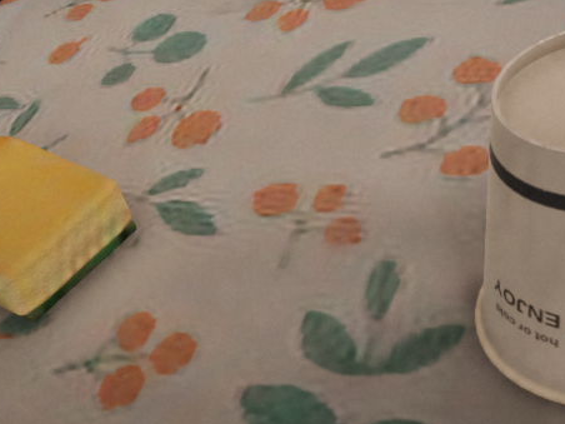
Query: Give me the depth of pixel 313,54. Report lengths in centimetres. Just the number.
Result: 40.6
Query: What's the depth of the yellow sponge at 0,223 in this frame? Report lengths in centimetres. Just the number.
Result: 32.1
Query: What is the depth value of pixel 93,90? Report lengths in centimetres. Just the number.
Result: 44.6
